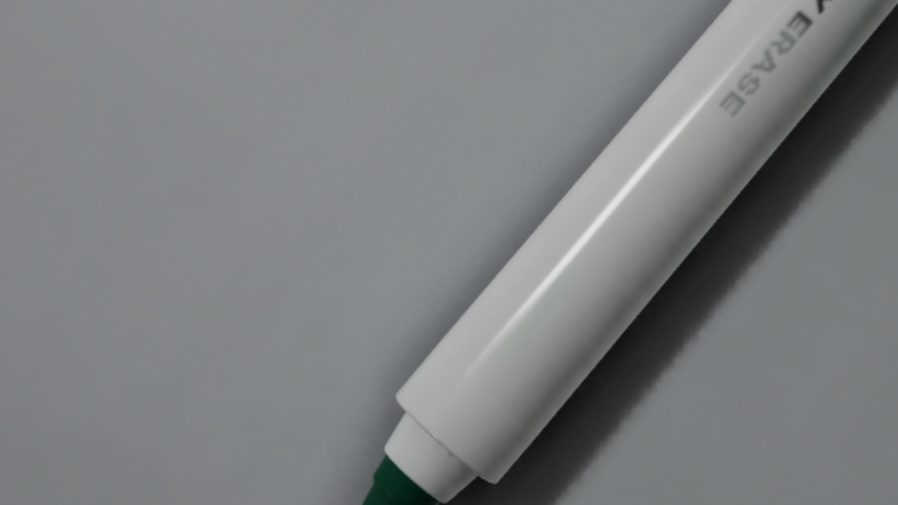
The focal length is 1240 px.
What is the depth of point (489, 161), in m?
0.19
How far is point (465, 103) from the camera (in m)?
0.19
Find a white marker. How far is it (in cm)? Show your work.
Location: (788, 68)
Opposite edges: (577, 179), (679, 265)
Apparent size = sqrt((679 - 577)^2 + (265 - 179)^2) = 133 px
Physical size: about 1.8 cm
Distance from the camera = focal length * physical size / apparent size = 1240 * 1.8 / 133 = 16.8 cm
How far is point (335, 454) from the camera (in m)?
0.18
